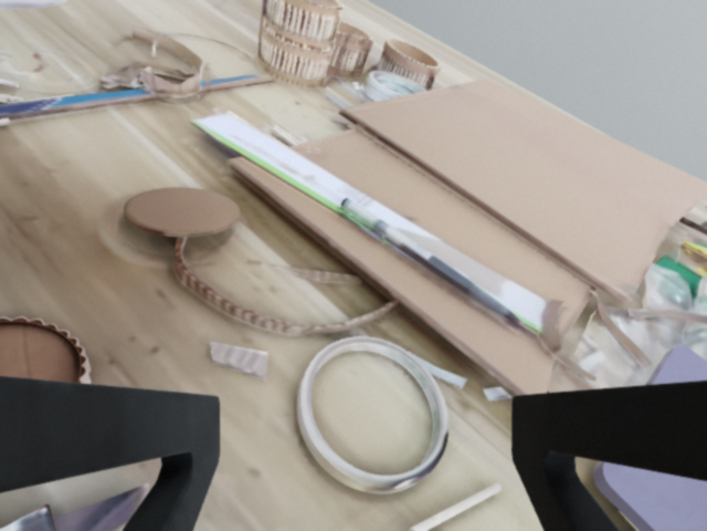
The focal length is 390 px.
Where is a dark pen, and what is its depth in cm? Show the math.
Location: (425, 258)
Endpoints: (386, 232), (524, 326)
Size in pixels = sqrt((524 - 386)^2 + (326 - 232)^2) = 167 px
Actual size: about 11.8 cm
Distance from the camera = focal length * actual size / size in pixels = 390 * 11.8 / 167 = 27.6 cm
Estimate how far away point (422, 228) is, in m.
0.332
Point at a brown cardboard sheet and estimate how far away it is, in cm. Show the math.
Location: (513, 258)
Endpoints: (328, 136), (579, 316)
Size in pixels = sqrt((579 - 328)^2 + (316 - 136)^2) = 309 px
Actual size: about 28.6 cm
Distance from the camera = focal length * actual size / size in pixels = 390 * 28.6 / 309 = 36.1 cm
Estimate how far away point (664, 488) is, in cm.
22.0
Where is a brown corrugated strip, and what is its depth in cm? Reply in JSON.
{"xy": [238, 313], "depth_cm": 24.0}
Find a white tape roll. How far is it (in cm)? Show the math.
Location: (306, 420)
Endpoints: (314, 357), (429, 472)
Size in pixels = sqrt((429 - 314)^2 + (472 - 357)^2) = 163 px
Actual size: about 8.7 cm
Distance from the camera = focal length * actual size / size in pixels = 390 * 8.7 / 163 = 20.8 cm
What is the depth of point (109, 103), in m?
0.355
